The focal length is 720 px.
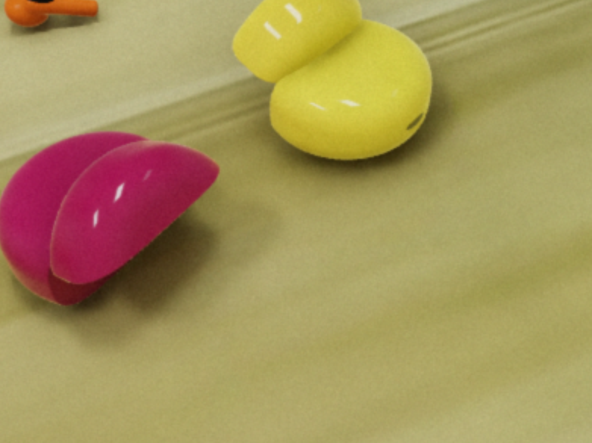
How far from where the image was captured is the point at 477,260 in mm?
187

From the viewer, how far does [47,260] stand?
0.528 feet

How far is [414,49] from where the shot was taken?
0.21 meters

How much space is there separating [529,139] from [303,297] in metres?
0.09

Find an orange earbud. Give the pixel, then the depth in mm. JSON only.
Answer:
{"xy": [23, 15], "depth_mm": 248}

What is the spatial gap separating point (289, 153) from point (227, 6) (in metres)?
0.08

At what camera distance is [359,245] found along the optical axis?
0.626 feet

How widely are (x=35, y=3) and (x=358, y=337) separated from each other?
0.545ft

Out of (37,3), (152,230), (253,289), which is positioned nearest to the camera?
(152,230)

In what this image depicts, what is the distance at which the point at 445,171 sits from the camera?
0.682 feet

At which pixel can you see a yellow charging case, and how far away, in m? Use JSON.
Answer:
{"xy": [330, 89], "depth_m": 0.195}

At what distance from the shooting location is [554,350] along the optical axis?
0.561 feet

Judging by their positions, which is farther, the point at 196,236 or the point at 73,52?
the point at 73,52

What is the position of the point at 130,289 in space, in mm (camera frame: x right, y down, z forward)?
(-42, 17, 182)

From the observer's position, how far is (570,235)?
0.19 metres

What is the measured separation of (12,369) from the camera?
16.8 cm

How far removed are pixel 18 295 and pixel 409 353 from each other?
0.10m

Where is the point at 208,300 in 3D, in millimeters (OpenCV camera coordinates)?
(-22, 19, 180)

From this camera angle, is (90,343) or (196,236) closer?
(90,343)

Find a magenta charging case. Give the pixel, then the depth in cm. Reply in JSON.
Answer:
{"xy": [102, 177], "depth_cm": 15.3}
